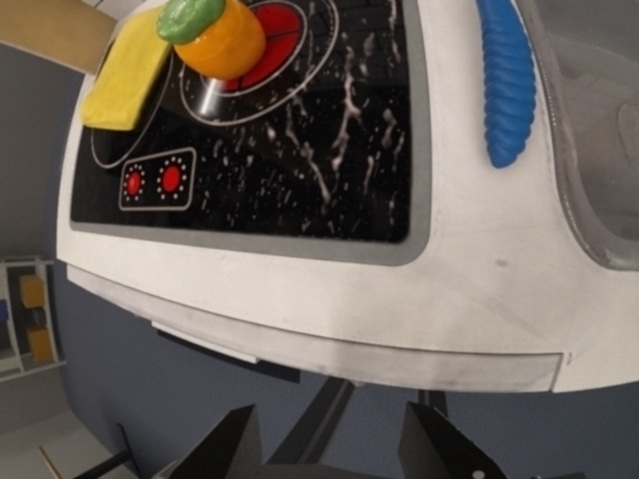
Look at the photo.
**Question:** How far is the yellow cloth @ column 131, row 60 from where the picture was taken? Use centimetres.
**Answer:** 14 centimetres.

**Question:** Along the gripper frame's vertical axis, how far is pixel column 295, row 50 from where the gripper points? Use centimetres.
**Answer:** Up: 15 centimetres.

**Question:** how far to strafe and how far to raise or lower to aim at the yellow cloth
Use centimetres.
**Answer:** Left: 15 centimetres; up: 20 centimetres.

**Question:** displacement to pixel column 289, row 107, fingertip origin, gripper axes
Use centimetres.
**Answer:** Left: 2 centimetres; up: 12 centimetres; forward: 4 centimetres.

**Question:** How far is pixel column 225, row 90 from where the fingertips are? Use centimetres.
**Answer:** 15 centimetres.

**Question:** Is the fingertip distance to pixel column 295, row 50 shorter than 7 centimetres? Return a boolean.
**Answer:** False

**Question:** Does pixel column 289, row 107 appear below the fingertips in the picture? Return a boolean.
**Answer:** False.

